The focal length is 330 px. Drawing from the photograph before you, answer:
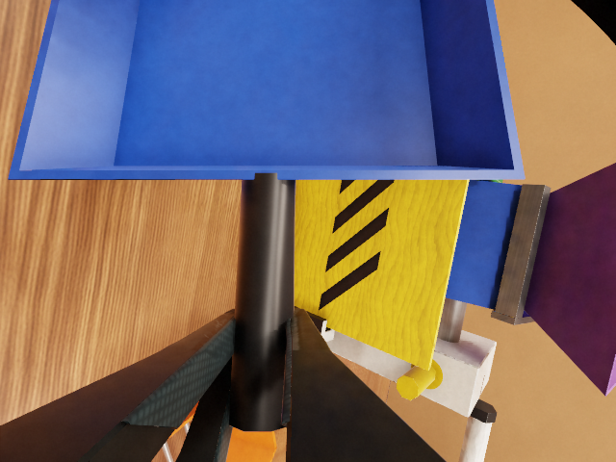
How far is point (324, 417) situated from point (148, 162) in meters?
0.112

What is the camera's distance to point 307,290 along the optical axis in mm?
277

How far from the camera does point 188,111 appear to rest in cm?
12.6

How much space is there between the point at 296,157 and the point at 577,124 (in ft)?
1.859

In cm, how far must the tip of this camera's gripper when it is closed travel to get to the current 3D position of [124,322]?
15.3

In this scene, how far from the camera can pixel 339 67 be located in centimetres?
13.1

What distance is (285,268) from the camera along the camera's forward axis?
0.091m

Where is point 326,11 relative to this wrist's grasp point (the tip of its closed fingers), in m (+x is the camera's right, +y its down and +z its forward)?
(0.020, -0.123, 0.037)

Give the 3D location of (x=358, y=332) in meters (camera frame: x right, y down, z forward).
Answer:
(0.038, 0.076, 0.246)

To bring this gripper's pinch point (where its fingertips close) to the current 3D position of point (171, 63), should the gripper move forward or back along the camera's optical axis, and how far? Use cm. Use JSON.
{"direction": "forward", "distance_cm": 3.1}

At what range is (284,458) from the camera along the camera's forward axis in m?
0.386

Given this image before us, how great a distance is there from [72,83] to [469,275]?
257mm

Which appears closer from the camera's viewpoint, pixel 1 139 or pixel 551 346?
pixel 1 139

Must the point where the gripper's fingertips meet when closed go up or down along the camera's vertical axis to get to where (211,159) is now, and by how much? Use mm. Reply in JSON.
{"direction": "up", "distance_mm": 57}

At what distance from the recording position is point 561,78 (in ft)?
1.664

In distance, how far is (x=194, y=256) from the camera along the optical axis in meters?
0.241

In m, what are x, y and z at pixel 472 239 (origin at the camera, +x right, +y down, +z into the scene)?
(0.123, 0.006, 0.246)

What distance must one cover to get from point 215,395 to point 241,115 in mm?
96

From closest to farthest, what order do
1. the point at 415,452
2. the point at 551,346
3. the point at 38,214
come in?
1. the point at 415,452
2. the point at 38,214
3. the point at 551,346

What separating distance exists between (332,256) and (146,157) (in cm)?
16.9

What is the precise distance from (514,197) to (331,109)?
0.178 meters

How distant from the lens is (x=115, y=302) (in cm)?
20.2

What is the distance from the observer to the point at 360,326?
0.245m

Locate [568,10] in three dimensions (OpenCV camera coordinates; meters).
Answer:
(0.403, -0.342, 0.508)

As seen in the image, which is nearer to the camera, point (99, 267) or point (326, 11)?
point (326, 11)

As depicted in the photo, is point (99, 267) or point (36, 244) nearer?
point (36, 244)

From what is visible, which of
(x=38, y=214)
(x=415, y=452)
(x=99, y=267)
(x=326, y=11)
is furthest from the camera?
(x=99, y=267)
